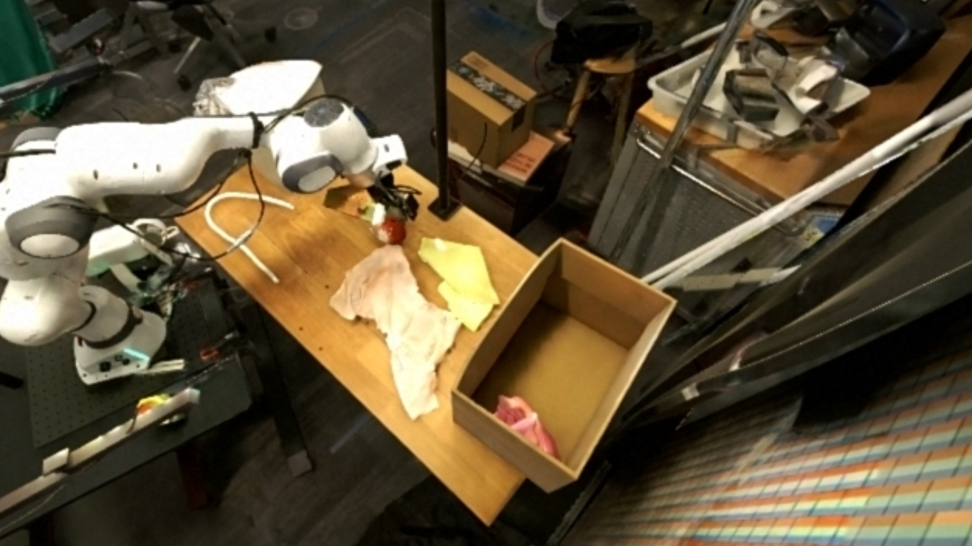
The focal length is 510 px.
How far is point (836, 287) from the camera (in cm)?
81.0
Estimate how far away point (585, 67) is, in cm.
192.0
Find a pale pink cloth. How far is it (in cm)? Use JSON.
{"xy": [383, 281], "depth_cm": 132.4}
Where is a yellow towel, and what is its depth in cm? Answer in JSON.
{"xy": [467, 295], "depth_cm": 133.1}
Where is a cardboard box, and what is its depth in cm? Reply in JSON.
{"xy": [543, 351], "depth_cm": 126.1}
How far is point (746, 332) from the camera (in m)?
1.07
